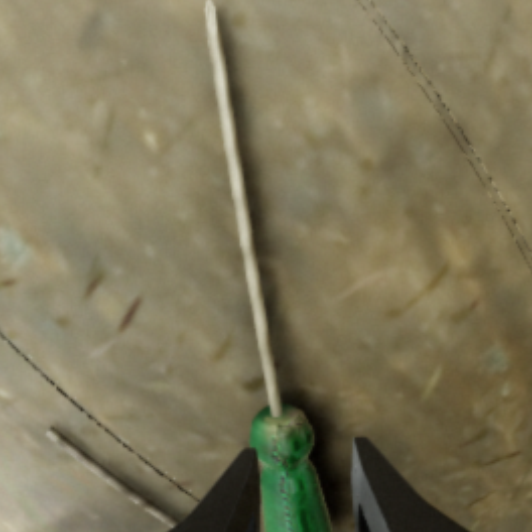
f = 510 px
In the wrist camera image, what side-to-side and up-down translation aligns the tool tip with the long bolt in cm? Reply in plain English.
6.4 centimeters to the left and 6.4 centimeters down to line up with the long bolt.
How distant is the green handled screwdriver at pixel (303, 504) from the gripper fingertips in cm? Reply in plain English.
Close to 6.4 centimeters.
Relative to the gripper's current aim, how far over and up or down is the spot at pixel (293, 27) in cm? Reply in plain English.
Move 0.4 centimeters to the left and 9.4 centimeters up.
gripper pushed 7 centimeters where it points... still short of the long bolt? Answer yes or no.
No.
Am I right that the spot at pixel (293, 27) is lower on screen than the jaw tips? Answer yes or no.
No.
